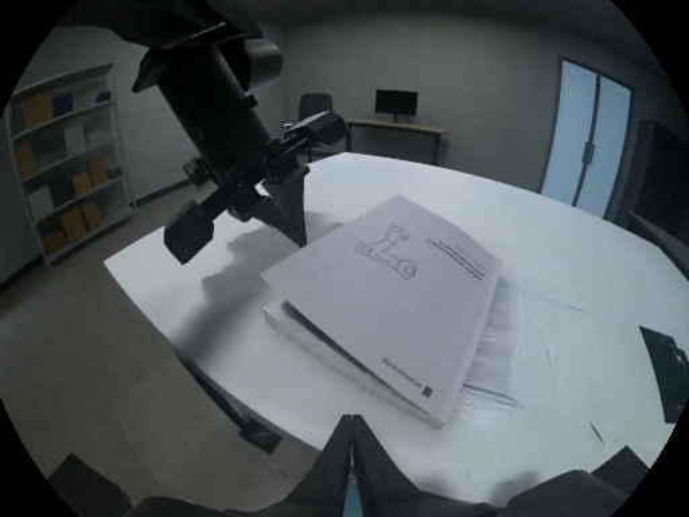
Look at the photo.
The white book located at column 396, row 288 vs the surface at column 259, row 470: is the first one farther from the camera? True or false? False
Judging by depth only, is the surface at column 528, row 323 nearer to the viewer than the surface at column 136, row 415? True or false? True
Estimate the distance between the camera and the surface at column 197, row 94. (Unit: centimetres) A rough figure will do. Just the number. 13
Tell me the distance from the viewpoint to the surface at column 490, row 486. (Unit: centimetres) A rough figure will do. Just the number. 9
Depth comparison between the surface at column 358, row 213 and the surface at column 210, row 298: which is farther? surface at column 358, row 213
